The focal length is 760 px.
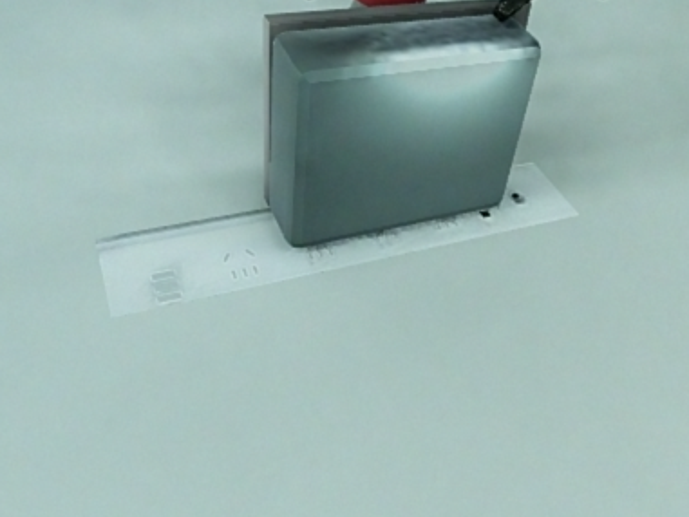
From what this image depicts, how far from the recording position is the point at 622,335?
44.5 cm

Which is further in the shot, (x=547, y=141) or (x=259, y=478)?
(x=547, y=141)

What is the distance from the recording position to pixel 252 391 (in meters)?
0.403

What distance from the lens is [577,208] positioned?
0.529 metres

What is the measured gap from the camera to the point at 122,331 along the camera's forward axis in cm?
42.5

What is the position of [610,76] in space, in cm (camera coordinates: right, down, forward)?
(24.8, -16.9, 67.4)

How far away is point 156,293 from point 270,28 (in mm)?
162

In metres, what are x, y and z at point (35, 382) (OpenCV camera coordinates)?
(-0.149, 0.059, 0.400)

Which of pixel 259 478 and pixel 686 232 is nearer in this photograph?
pixel 259 478

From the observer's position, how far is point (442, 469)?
1.233 feet

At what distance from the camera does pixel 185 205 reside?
50.2 cm

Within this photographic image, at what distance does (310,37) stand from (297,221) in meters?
0.109

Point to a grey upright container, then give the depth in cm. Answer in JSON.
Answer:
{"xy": [424, 120], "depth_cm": 43.7}

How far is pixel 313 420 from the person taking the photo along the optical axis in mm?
392

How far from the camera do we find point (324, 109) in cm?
40.6

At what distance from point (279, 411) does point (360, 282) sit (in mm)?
100

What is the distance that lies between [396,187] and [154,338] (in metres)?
0.163

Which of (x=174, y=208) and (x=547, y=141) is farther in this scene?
(x=547, y=141)
